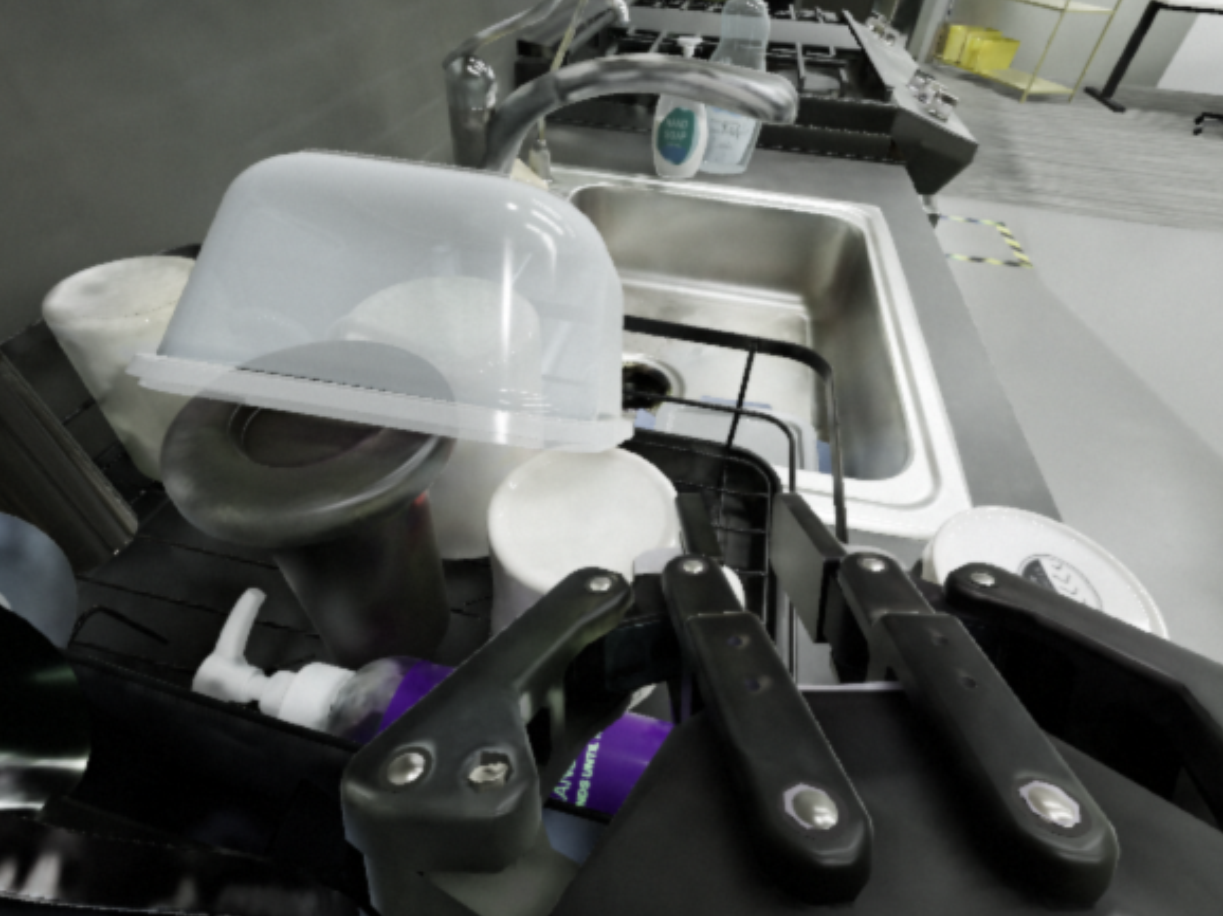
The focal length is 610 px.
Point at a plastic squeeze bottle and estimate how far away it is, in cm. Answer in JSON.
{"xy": [750, 37], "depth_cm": 74.6}
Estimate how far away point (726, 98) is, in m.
0.475
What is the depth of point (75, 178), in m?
0.336
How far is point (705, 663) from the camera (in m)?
0.087
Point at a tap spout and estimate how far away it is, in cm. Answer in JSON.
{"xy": [538, 94], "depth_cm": 51.0}
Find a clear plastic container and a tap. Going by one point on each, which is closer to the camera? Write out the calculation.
Clear plastic container: at (538, 362), depth ≈ 19.7 cm
Tap: at (472, 79), depth ≈ 51.1 cm
Compare the depths: 19.7 < 51.1
Closer: clear plastic container
